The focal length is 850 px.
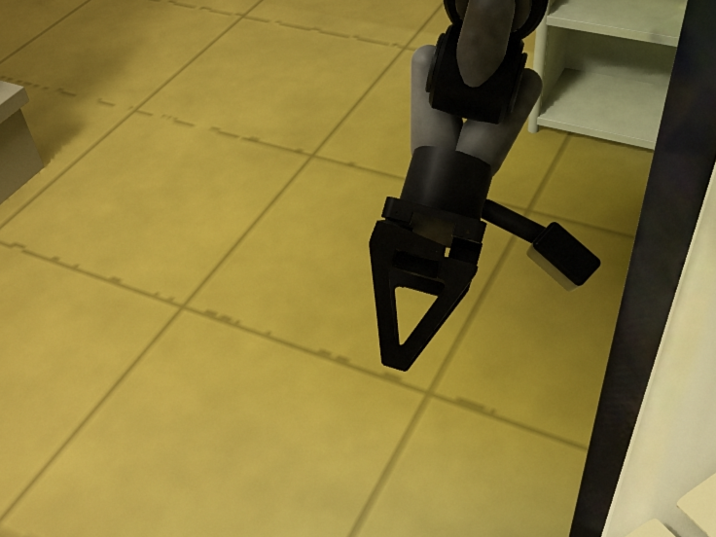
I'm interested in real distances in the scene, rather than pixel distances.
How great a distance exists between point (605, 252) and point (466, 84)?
1499 mm

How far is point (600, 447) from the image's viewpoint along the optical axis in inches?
21.75

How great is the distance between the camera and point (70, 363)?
1818 mm

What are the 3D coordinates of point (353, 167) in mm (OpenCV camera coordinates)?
(-12, -264, 2239)

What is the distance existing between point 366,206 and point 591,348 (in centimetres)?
67.1

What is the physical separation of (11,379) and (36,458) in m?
0.23

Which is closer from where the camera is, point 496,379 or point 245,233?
point 496,379

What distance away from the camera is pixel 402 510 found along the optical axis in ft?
4.97

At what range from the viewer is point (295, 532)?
1498 mm

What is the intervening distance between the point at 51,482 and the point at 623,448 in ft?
4.37

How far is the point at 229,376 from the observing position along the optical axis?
176.1cm

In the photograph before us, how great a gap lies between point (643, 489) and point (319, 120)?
89.83 inches

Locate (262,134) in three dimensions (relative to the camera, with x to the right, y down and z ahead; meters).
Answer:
(-0.267, -0.372, 2.375)

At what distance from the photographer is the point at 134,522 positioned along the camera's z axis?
1.53 meters

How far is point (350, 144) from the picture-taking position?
231.4cm

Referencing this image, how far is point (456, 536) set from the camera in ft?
4.83

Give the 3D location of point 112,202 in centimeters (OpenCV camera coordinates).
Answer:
(-63.5, -17.0, 220.3)

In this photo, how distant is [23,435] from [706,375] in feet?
5.56

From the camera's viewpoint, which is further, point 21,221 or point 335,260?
point 21,221

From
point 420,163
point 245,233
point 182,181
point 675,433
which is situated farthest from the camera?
point 182,181

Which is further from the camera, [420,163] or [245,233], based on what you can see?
[245,233]

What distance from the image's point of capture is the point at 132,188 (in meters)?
2.24

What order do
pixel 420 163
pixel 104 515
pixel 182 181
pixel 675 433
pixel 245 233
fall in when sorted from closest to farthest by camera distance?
pixel 675 433
pixel 420 163
pixel 104 515
pixel 245 233
pixel 182 181
